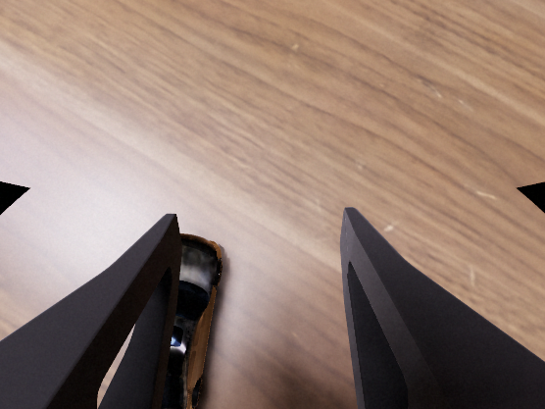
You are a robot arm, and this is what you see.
far object point (438, 120) vs point (70, 323): Point (438, 120)
spatial distance point (2, 290) to point (438, 120): 20 centimetres
lens-to-point (2, 290) distance: 20 centimetres
point (192, 64) distance from lens: 22 centimetres
